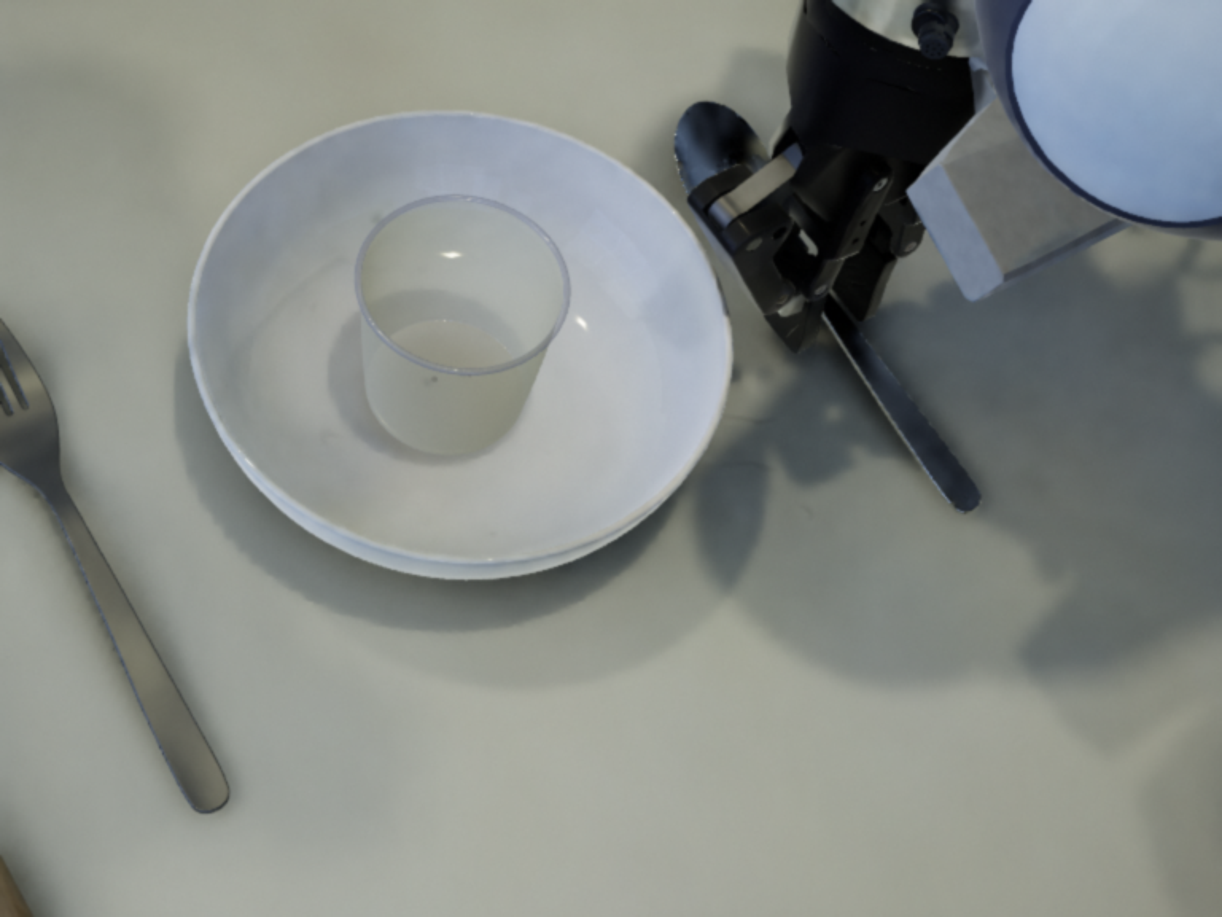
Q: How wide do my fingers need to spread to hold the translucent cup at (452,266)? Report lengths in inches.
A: 2.6 inches
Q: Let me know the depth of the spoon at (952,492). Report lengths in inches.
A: 28.3 inches
